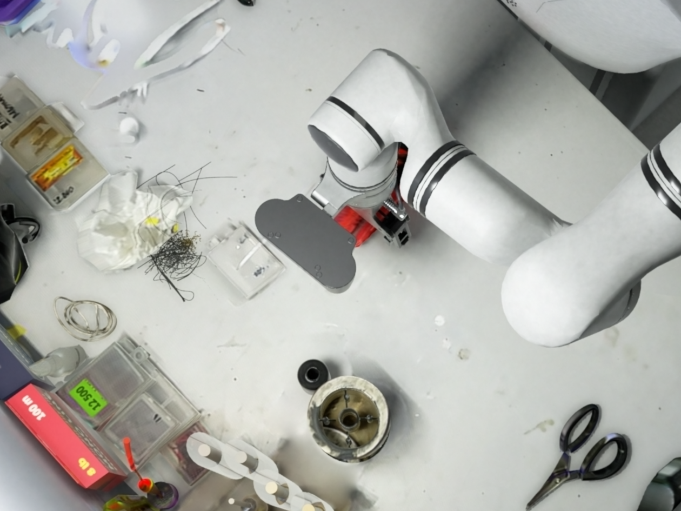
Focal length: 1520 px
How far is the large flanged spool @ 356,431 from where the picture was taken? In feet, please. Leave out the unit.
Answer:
4.7
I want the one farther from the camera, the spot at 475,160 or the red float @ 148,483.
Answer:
red float @ 148,483
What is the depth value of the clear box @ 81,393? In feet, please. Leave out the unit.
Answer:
4.6
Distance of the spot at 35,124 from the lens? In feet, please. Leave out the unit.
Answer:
4.9
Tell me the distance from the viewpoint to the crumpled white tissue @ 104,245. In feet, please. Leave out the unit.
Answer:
4.8
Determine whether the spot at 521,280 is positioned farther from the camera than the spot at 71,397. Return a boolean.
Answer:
false
